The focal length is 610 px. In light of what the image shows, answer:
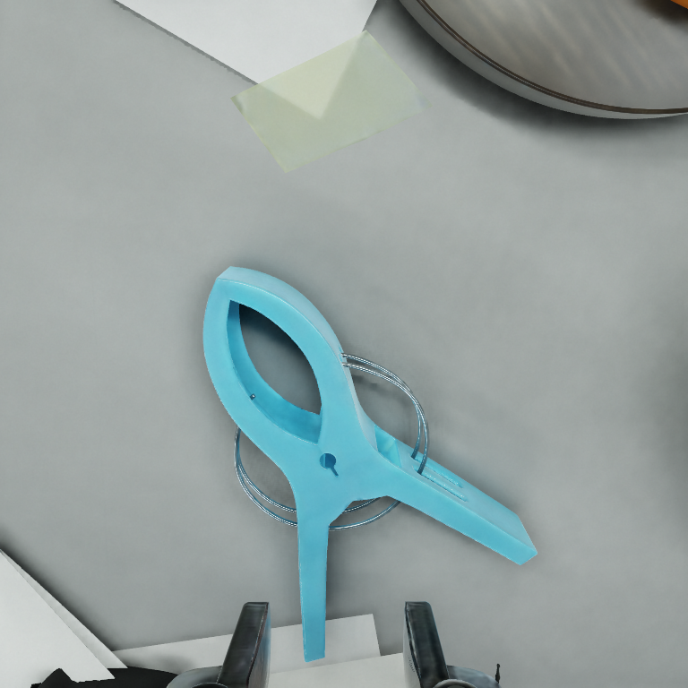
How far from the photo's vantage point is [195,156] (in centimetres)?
17.3

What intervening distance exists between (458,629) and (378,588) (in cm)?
3.3

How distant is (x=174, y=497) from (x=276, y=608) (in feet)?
0.176

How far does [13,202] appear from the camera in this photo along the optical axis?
0.175m

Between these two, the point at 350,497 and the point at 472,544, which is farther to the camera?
the point at 472,544

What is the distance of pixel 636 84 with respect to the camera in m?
0.154

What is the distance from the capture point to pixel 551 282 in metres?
0.184

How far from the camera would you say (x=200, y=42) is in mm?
163

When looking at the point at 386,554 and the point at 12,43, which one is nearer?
the point at 12,43

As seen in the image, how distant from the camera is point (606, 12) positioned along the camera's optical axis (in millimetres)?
149

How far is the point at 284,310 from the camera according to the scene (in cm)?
16.1

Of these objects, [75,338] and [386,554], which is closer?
[75,338]

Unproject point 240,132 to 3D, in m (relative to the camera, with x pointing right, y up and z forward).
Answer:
(-0.029, 0.059, 0.171)

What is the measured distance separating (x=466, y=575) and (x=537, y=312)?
9.4 centimetres

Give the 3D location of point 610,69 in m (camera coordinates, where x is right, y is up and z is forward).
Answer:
(0.066, 0.068, 0.152)

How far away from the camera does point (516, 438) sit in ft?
0.645

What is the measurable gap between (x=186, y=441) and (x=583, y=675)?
0.541 ft
